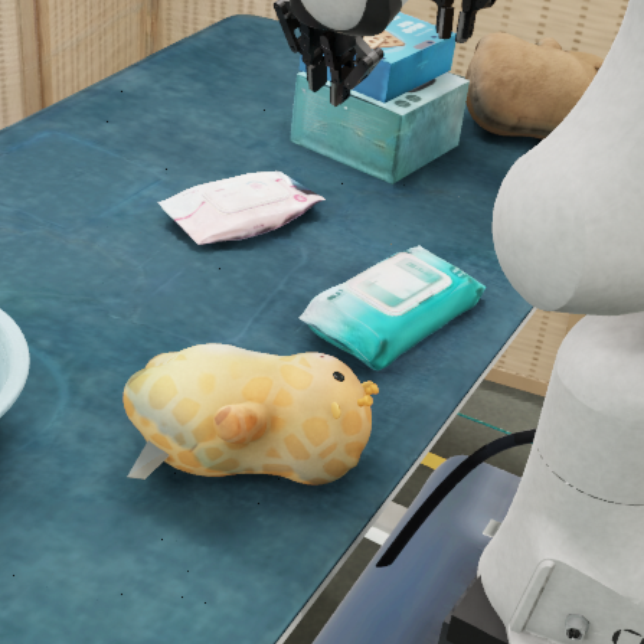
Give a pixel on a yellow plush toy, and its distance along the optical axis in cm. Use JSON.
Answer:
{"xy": [258, 417], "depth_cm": 93.8}

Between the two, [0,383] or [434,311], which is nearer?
[0,383]

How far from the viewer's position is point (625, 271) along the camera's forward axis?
65.5 cm

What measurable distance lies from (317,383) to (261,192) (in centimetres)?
43.7

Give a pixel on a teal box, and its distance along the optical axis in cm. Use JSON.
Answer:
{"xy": [362, 147], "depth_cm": 148.2}

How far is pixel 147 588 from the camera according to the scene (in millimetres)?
895

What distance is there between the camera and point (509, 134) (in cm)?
161.0

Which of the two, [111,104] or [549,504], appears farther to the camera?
[111,104]

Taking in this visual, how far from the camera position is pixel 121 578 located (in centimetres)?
90.0

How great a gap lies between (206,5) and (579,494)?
179.5 cm

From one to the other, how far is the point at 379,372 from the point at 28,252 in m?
0.404

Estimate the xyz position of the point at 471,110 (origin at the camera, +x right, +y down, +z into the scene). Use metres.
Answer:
(0.204, -0.288, 1.601)

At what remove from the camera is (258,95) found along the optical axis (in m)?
1.658

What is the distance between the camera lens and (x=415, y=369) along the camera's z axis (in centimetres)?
116.1

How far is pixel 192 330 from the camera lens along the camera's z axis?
1.176 metres

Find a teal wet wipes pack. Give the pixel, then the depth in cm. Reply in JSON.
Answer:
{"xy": [386, 322], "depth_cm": 114.9}

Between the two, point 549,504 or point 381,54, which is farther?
point 381,54

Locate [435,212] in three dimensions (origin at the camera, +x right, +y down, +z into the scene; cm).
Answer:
(13.8, -13.3, 143.1)

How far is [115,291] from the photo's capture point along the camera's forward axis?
1218mm

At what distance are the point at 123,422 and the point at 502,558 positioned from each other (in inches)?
14.37
